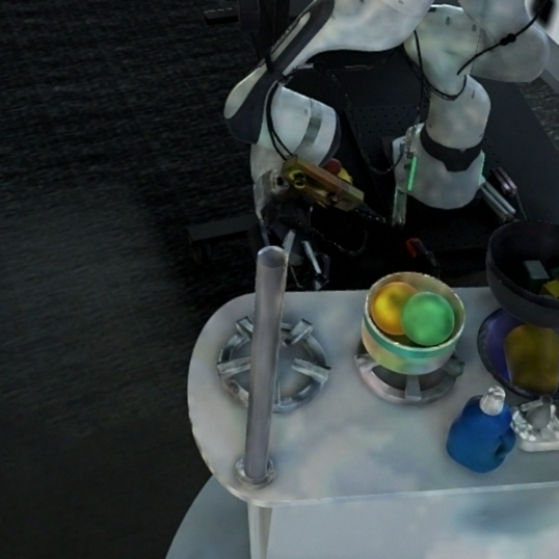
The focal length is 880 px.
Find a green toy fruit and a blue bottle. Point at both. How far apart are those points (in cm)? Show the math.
Green toy fruit: at (426, 325), depth: about 102.0 cm
Blue bottle: at (477, 453), depth: about 99.1 cm
Gap across the image: about 15.2 cm
Depth gap = 102.0 - 99.1 = 2.9 cm
Straight-line distance = sqrt(gap across the image^2 + depth gap^2) = sqrt(15.2^2 + 2.9^2) = 15.5 cm
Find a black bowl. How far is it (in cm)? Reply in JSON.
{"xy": [538, 313], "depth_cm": 112.2}
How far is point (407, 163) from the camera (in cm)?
176.4
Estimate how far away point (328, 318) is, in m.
1.153
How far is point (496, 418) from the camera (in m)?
0.955
